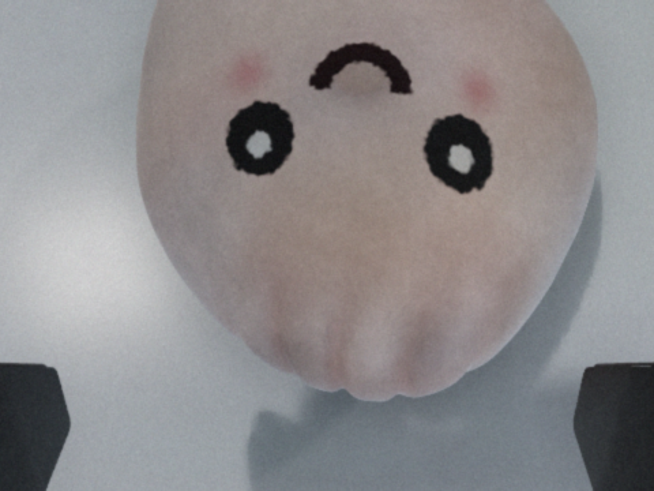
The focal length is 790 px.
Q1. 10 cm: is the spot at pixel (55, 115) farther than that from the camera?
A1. yes

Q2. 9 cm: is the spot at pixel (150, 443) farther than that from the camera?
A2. yes

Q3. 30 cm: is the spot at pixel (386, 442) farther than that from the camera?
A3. no

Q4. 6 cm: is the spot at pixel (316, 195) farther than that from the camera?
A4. yes

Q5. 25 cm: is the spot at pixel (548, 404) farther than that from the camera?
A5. no

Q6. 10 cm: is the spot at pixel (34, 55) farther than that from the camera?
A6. yes

